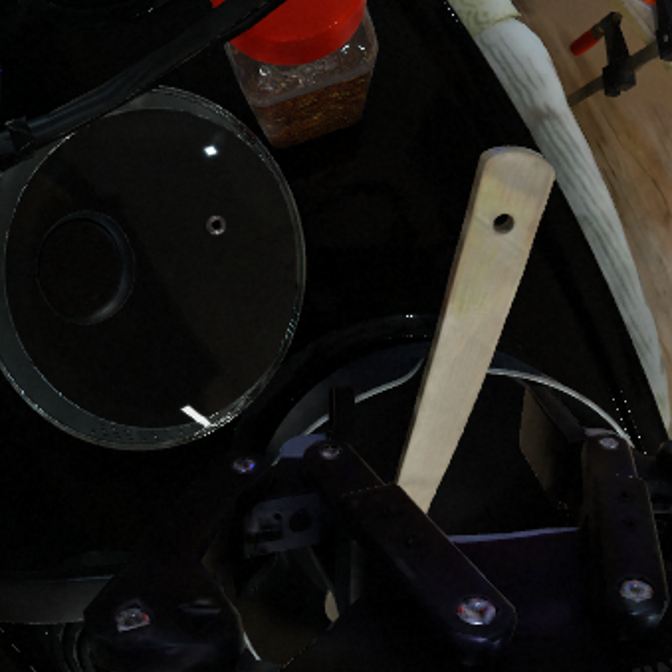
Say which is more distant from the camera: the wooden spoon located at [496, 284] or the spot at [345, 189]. spot at [345, 189]
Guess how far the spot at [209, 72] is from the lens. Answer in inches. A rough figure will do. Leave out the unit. 12
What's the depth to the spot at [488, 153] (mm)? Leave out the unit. 157
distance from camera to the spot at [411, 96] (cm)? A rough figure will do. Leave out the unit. 30
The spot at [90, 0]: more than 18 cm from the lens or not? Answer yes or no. Yes
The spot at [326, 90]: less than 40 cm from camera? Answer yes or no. Yes
